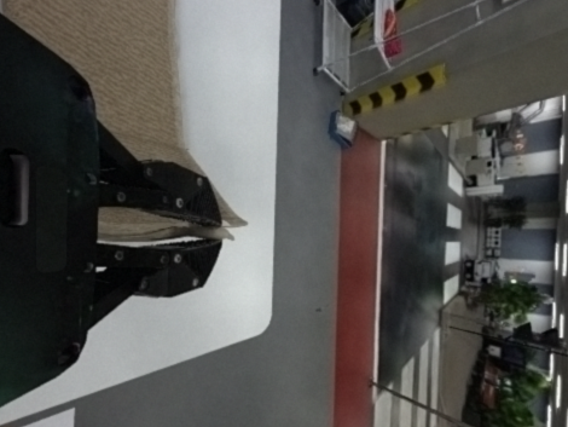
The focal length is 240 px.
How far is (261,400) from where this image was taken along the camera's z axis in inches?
55.54

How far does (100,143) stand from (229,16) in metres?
0.502

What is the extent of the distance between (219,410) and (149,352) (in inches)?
49.30

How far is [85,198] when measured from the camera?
0.070m

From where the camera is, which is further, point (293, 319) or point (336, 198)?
point (336, 198)

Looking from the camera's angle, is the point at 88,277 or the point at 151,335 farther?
the point at 151,335

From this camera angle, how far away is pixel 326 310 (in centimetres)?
193.3

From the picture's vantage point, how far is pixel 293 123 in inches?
69.60

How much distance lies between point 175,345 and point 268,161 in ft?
1.242

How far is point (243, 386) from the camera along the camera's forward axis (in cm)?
133.2

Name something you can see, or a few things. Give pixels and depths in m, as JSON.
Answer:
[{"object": "blue bin", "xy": [331, 131], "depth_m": 2.022}, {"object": "rack", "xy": [377, 42], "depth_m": 1.689}]

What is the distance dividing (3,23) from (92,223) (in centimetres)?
4.3

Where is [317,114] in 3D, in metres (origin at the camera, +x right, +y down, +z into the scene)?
(0.281, -0.755, 1.970)

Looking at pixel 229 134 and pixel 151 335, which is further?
pixel 229 134

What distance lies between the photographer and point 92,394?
2.938 feet

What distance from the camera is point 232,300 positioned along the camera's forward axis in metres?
0.443

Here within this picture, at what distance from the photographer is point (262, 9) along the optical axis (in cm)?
53.7

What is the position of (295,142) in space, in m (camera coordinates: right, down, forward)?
(0.099, -0.486, 1.775)
